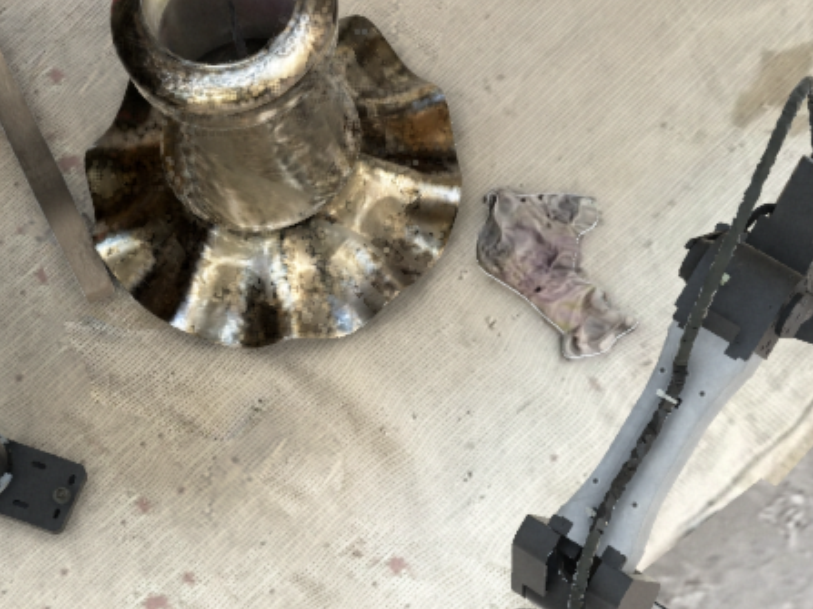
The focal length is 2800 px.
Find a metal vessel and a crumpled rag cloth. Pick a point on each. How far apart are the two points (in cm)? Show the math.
Metal vessel: pixel (248, 219), depth ≈ 251.9 cm
Crumpled rag cloth: pixel (535, 257), depth ≈ 258.0 cm
Gap in the image plane ≈ 26.6 cm
Depth gap = 258.0 - 251.9 = 6.1 cm
Distance = √(gap in the image plane² + depth gap²) = √(26.6² + 6.1²) = 27.3 cm
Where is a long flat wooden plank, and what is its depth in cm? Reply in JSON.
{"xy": [31, 159], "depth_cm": 266.9}
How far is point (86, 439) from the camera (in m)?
2.585
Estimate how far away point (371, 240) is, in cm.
256.9
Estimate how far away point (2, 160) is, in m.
2.701
